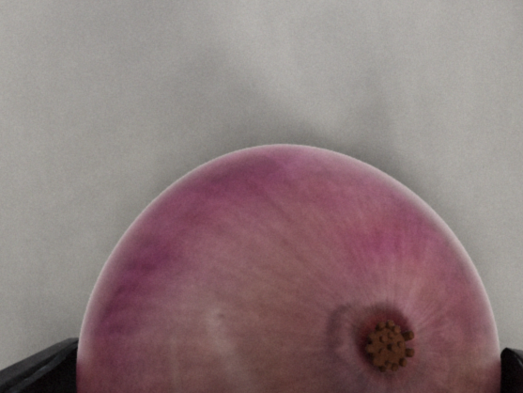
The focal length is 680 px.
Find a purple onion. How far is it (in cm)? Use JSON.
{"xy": [335, 368], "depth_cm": 10.4}
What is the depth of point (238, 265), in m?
0.107
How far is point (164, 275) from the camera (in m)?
0.108
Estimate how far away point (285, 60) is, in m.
0.166
